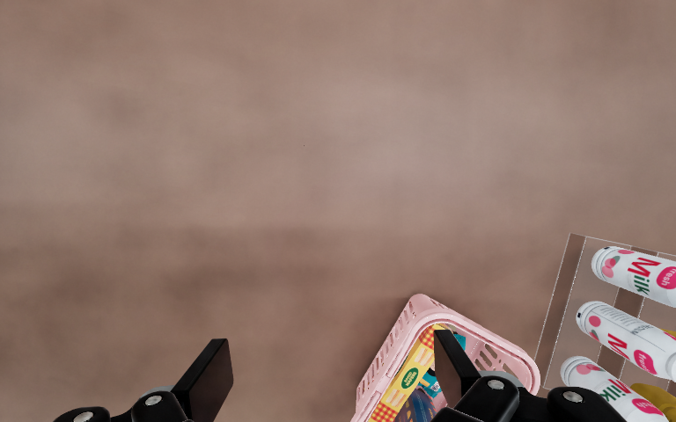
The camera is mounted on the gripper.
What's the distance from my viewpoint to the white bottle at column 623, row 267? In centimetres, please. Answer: Approximately 50.9cm.
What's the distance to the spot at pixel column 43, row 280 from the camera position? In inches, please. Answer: Approximately 25.5in.
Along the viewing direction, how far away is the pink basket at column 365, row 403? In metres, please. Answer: Approximately 0.499m.
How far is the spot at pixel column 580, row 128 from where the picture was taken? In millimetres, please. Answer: Approximately 599mm.
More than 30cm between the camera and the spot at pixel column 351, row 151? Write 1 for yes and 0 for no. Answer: 1
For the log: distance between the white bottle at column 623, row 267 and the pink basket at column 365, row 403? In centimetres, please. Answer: Approximately 43.8cm.
